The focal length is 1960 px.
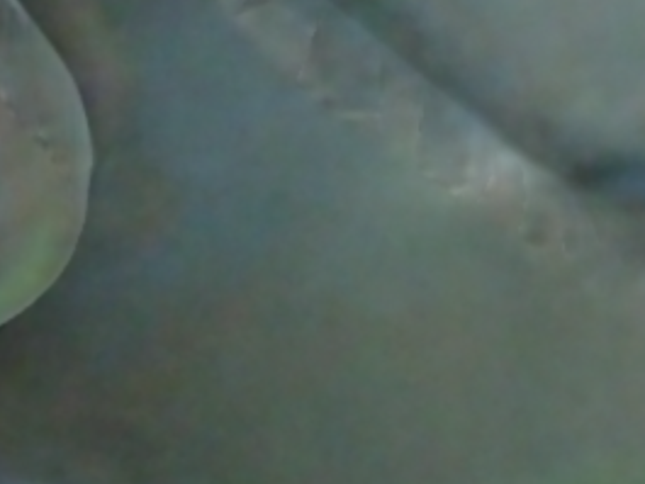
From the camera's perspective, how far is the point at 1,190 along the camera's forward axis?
0.12 metres

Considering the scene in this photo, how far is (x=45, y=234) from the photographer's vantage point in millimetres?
123

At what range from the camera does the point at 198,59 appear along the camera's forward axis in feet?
0.59

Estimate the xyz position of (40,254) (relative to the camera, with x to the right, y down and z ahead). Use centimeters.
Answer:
(-1.7, 0.1, 12.3)

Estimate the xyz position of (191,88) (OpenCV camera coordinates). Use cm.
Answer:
(-1.2, -1.4, 17.9)

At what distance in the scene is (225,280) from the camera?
18.3cm

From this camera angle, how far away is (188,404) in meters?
0.18

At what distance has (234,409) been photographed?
0.18 metres

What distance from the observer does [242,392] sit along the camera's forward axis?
0.18 metres

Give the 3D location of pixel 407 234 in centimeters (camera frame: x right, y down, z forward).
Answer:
(0.8, -0.1, 18.7)

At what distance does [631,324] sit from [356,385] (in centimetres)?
2.9

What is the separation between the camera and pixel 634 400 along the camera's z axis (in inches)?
7.69

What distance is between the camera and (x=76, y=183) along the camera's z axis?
130 millimetres
